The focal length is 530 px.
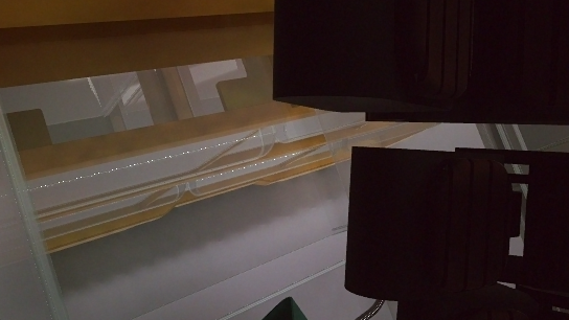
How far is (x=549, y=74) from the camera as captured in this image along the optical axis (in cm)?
6.0

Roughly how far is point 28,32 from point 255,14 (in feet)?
0.108

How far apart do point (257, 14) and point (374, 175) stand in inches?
1.30

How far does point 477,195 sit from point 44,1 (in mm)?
60

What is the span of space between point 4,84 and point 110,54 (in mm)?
15

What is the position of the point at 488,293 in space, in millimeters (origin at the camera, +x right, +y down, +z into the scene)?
(37, 24, 95)

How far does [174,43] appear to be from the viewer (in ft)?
0.264

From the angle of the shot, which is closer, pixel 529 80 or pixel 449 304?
pixel 529 80

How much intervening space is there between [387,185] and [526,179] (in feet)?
0.102

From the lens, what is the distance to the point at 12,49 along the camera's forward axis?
6.5 centimetres

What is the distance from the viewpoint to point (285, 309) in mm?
112

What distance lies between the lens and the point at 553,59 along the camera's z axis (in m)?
0.061

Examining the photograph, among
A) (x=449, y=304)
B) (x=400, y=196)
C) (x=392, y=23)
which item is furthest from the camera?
(x=449, y=304)

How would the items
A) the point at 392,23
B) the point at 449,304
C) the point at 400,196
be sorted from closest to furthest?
1. the point at 392,23
2. the point at 400,196
3. the point at 449,304

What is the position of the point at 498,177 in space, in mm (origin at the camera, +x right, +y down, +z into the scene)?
(30, 2, 73)

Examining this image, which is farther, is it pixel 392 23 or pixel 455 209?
pixel 455 209

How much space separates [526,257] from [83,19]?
0.072 m

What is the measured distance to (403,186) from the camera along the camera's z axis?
67 millimetres

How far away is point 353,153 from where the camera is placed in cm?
7.2

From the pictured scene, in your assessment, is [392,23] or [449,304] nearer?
[392,23]

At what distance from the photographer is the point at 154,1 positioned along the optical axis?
7.3cm

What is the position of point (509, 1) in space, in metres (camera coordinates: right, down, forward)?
(0.026, -0.018, 0.061)

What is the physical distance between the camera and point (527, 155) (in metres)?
0.082
